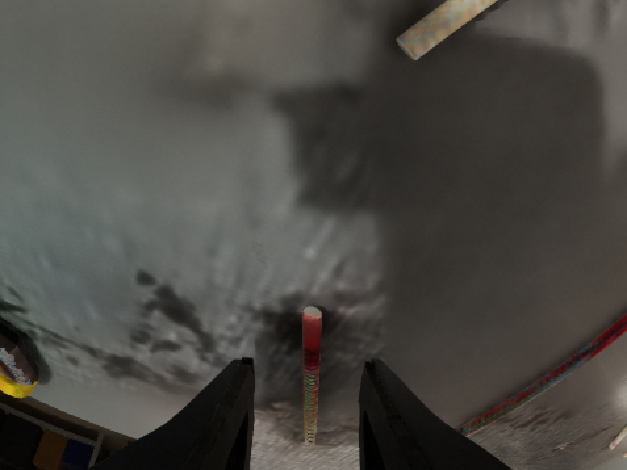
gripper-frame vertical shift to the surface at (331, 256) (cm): 3.3 up
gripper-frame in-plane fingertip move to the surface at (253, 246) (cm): 1.3 left and 3.6 up
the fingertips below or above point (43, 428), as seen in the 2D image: above
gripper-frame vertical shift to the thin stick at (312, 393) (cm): 1.8 down
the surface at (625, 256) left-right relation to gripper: right
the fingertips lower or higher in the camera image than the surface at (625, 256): lower
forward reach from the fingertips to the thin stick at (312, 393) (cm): 1.1
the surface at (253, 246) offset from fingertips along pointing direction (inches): 0.2
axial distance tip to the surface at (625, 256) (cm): 0.5
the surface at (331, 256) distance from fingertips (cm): 3.4
